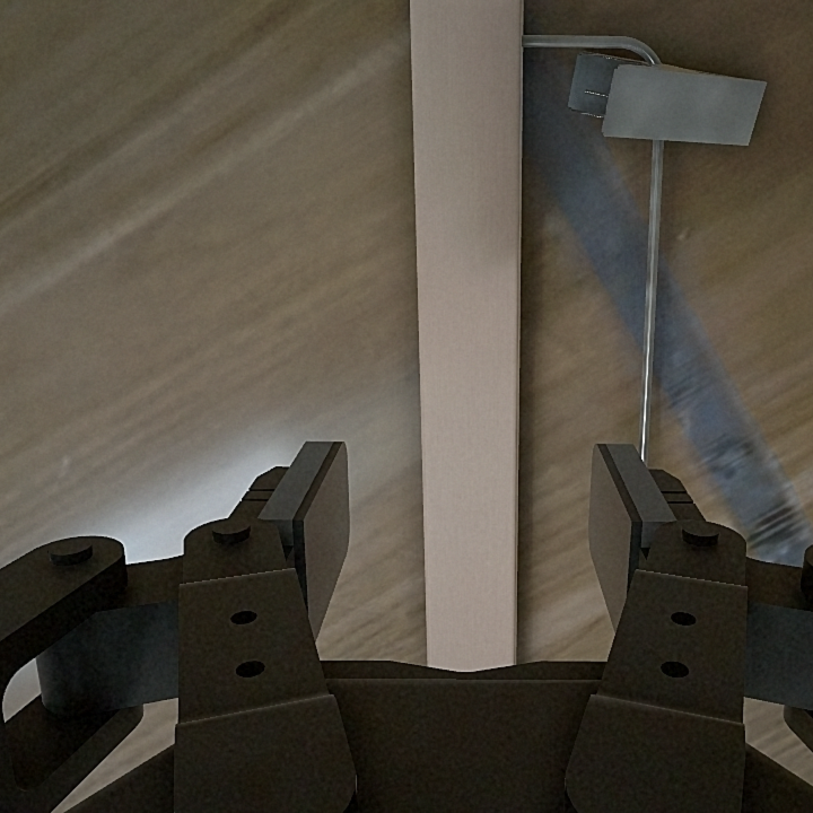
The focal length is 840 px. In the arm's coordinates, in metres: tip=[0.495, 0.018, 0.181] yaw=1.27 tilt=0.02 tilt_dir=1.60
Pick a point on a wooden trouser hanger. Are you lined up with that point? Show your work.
Wooden trouser hanger: pixel (482, 111)
Spot straight below the gripper: (466, 382)
Gap right in the image ≈ 0.003 m
Gap up in the image ≈ 0.070 m
Image right, in the arm's axes = (cos(yaw), sin(yaw)) = (cos(1.27), sin(1.27)) = (0.296, 0.955)
Image up, in the arm's axes = (-sin(yaw), cos(yaw)) = (-0.955, 0.296)
Move = gap right × image right + gap up × image up = 0.003 × (0.296, 0.955) + 0.070 × (-0.955, 0.296) = (-0.066, 0.024) m
Target = tip + move = (0.495, 0.018) + (-0.066, 0.024) = (0.429, 0.042) m
Length of the move = √((-0.066)² + 0.024²) = 0.070 m
Lined up (within 0.02 m)? 0.070 ≥ 0.02, so no
